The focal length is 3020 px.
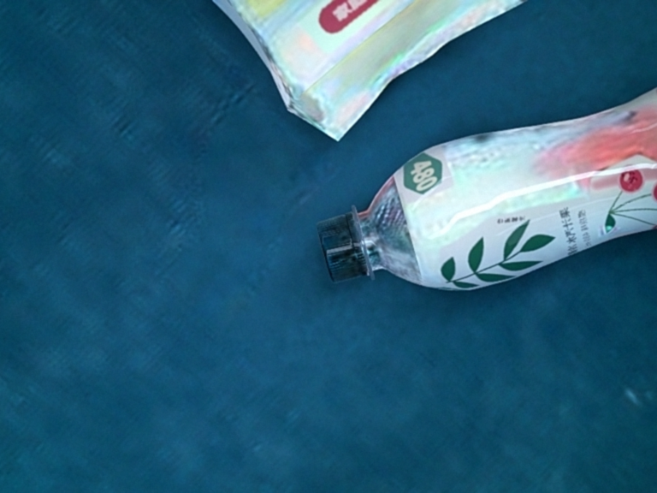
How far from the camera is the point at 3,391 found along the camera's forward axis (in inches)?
55.79

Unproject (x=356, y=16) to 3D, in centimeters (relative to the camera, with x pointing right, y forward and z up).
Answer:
(1.3, 137.3, 10.4)

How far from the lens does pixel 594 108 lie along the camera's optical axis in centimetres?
142.3

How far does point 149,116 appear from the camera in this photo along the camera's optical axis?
1.44m

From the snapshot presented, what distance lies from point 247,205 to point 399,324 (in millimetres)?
93

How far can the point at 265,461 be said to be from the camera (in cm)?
139.7

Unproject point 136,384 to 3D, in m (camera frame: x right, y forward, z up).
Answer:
(-0.090, 1.412, -0.065)

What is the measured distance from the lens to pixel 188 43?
1.45 meters

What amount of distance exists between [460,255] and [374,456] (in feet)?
0.35

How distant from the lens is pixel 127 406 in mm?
1410

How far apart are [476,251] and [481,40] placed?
0.427 ft

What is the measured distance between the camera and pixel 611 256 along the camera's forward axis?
1.41 m

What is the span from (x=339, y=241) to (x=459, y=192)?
0.06 meters

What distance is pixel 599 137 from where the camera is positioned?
1359 millimetres
